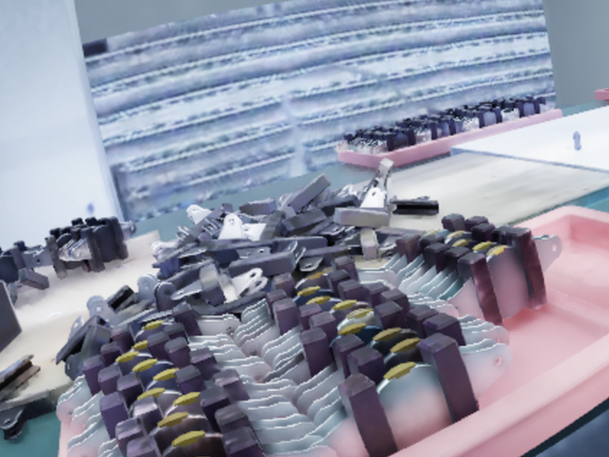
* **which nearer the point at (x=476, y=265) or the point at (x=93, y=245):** the point at (x=476, y=265)
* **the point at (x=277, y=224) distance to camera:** 59 centimeters
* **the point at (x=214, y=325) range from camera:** 36 centimeters
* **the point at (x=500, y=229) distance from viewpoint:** 37 centimeters
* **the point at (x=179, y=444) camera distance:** 23 centimeters
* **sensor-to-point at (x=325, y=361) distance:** 29 centimeters
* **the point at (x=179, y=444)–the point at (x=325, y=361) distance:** 9 centimeters
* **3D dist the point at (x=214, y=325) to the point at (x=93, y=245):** 40 centimeters
